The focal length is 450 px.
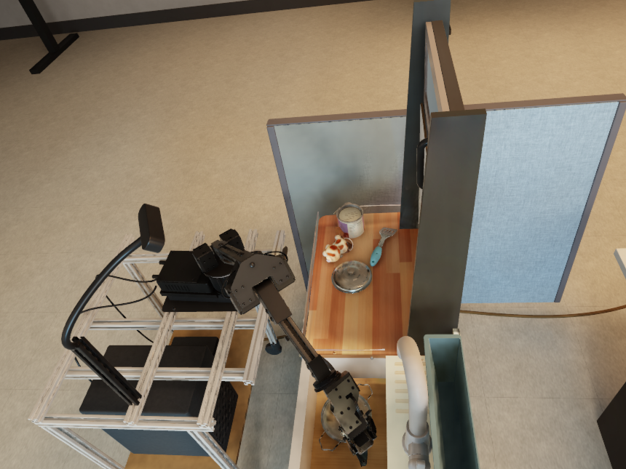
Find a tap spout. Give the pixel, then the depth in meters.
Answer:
[418, 374], 0.599 meters

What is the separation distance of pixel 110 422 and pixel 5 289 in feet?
4.44

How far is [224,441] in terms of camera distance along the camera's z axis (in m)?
1.12

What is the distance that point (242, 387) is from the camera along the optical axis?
124.8cm

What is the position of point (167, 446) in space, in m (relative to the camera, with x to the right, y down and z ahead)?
(-0.347, 0.505, 1.100)

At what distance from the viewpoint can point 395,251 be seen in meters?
1.03

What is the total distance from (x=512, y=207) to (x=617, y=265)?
61.1 centimetres

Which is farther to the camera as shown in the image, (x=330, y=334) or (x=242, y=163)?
(x=242, y=163)

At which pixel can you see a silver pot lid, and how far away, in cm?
(351, 277), 98.4 cm

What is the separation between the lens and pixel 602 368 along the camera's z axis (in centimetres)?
129.1

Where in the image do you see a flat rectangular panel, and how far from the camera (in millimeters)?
(439, 101), 565 millimeters

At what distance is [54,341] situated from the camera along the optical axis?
5.504ft

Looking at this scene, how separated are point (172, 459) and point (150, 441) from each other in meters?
0.10

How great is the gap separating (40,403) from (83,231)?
131.6 cm

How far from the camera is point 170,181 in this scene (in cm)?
224.6

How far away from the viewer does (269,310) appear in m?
0.70

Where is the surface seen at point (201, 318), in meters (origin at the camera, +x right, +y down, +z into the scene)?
(-0.247, 0.187, 1.015)

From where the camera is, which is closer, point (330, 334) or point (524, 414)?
point (330, 334)

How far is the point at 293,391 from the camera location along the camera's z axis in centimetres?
139.7

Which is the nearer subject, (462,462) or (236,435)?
(462,462)
